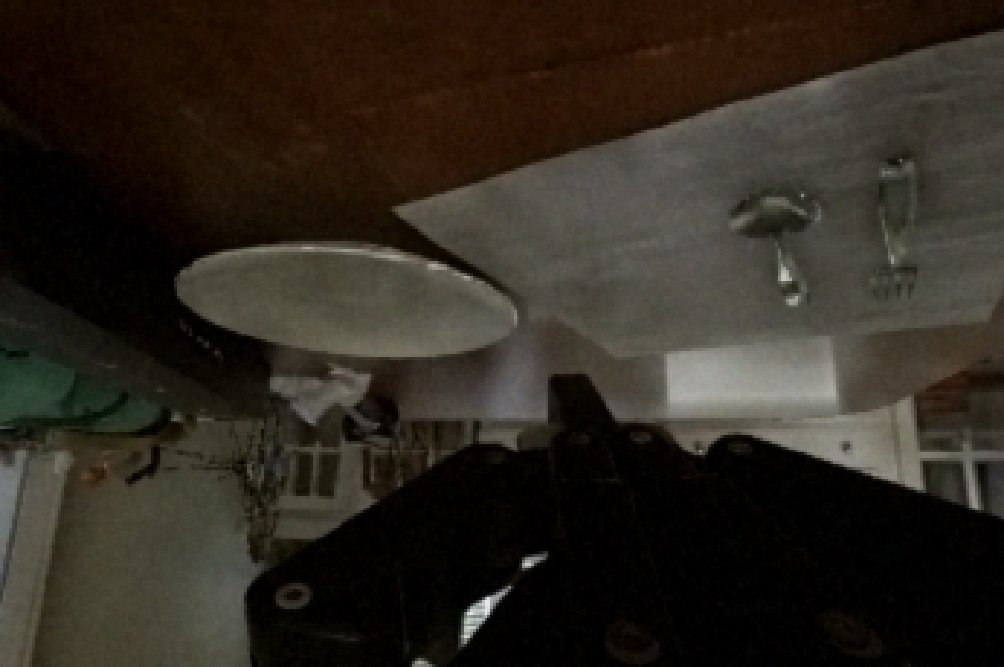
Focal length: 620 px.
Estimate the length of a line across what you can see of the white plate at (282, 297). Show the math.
True size ≈ 21.0 cm
Opposite edges: (179, 298), (504, 298)
Size in pixels = 504 - 179 = 325 px
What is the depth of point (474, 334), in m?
0.470
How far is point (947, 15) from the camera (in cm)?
19.2
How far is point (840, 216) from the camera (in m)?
0.314
